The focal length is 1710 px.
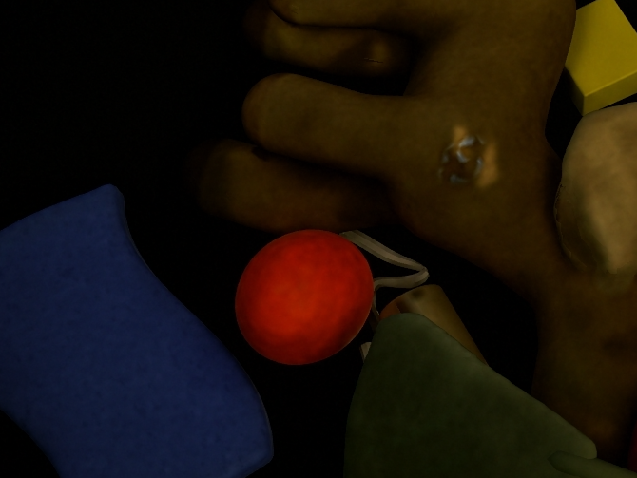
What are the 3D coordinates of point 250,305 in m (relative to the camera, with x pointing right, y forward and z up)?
(-0.021, 0.533, -0.021)

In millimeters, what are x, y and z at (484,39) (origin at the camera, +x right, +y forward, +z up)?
(55, 563, 66)

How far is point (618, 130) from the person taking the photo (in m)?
0.538

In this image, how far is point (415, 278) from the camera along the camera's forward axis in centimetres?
57.5

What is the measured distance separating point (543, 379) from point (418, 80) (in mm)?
110

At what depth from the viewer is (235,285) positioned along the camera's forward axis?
1.909 ft

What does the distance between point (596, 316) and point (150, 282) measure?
147 mm

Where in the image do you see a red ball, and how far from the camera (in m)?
[319, 286], 0.529 m

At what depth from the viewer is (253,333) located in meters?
0.539

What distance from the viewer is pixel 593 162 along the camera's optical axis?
20.94 inches

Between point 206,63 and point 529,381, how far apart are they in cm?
16.6

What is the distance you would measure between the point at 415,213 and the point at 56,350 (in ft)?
0.407

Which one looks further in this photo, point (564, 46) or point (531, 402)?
point (564, 46)

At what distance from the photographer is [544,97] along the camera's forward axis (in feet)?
1.860

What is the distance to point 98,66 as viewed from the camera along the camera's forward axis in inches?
24.45

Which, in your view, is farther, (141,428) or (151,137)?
(151,137)

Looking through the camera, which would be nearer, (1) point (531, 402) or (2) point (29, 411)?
(1) point (531, 402)

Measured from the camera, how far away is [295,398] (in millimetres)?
564
